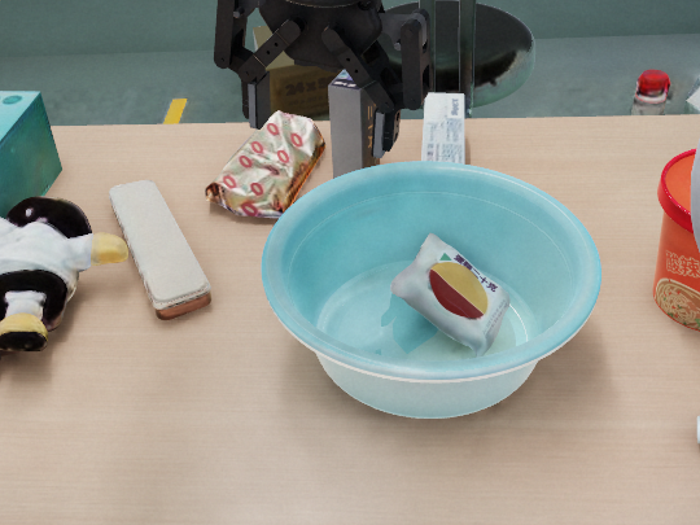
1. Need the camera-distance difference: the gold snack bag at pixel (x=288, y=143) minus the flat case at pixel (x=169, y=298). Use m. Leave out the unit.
0.165
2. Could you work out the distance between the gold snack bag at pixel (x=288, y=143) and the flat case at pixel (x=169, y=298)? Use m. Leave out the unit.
0.238
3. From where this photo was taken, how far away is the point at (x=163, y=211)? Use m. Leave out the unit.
0.823
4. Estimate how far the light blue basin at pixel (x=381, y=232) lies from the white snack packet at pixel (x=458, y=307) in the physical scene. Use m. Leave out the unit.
0.102
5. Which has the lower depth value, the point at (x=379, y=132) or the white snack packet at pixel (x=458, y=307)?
point at (x=379, y=132)
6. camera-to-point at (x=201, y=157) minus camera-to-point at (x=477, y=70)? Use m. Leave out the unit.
-0.465
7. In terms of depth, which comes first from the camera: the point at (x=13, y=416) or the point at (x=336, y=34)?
point at (x=336, y=34)
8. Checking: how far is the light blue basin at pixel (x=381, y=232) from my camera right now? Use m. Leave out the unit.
0.753
